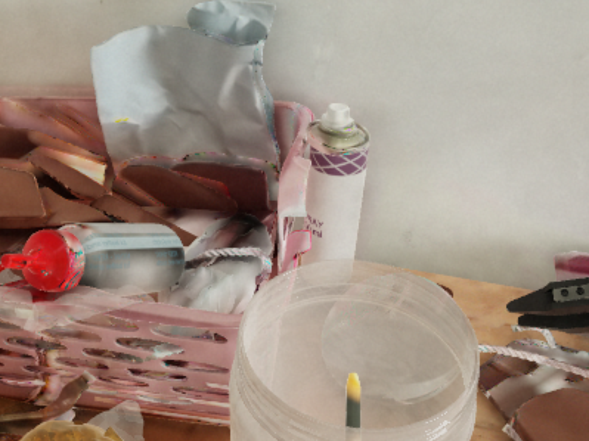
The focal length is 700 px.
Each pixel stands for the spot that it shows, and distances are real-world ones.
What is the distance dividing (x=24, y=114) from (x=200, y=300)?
0.901ft

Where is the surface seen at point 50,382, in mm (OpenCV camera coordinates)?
(-178, 119, 504)

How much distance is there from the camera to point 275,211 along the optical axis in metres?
0.613

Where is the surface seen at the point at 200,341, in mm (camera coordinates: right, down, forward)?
(-59, 76, 437)

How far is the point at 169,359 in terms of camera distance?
454mm

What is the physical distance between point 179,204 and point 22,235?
0.136 meters

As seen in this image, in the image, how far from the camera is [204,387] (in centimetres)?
47.3

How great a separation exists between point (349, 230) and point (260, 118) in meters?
0.118

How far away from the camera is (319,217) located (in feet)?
1.873

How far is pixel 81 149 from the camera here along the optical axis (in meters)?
0.632

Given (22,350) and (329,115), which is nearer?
(22,350)

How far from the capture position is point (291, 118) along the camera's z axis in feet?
1.938

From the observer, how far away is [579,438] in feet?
1.648

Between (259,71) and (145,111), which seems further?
(145,111)

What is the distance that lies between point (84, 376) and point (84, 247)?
0.082 meters

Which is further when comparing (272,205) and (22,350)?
(272,205)

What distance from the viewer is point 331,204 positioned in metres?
0.559
